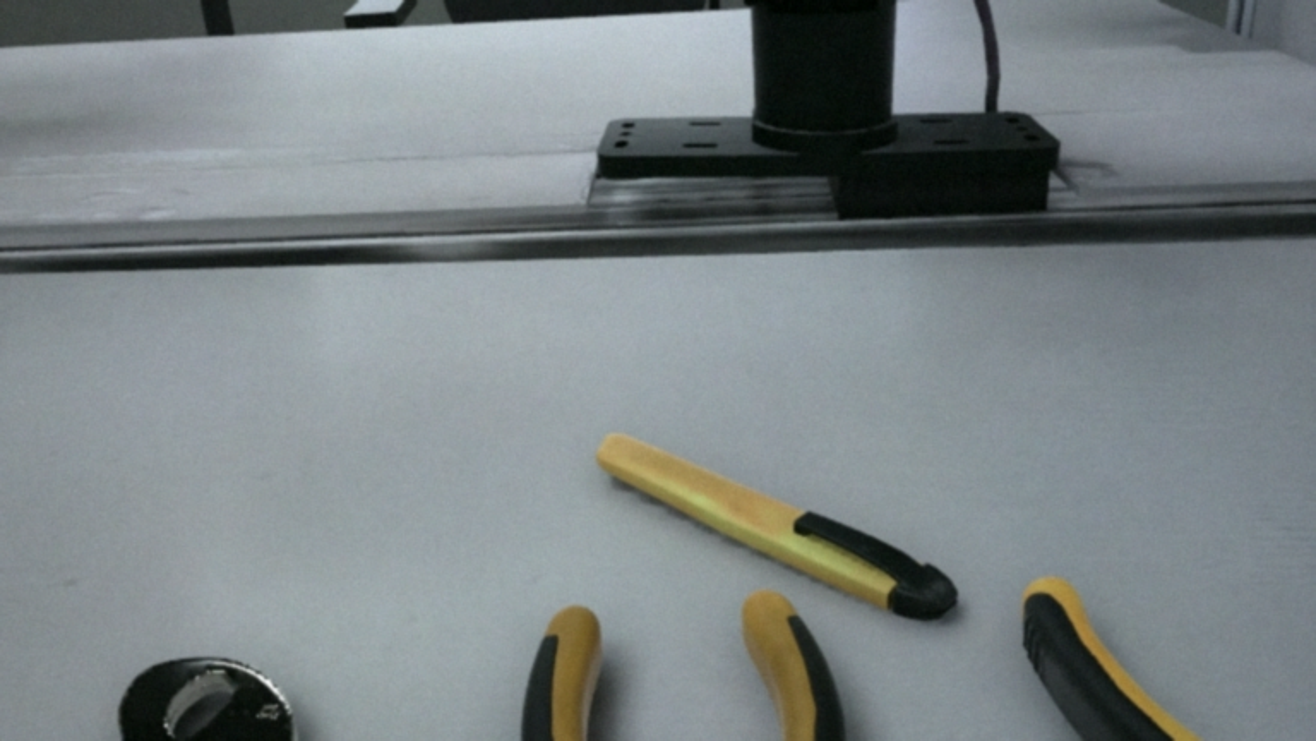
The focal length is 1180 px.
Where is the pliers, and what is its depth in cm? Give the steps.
Pixel: (1106, 705)
Edge pixels: (1059, 710), (1116, 661)
Size in the image = √((1116 - 1059)² + (710 - 661)²) = 75 px
Actual size ≈ 1.4 cm
Distance from the camera = focal length · actual size / size in the image = 1180 · 1.4 / 75 = 22.0 cm
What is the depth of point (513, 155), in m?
0.59
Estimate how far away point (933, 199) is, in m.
0.51
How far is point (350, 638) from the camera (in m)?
0.25
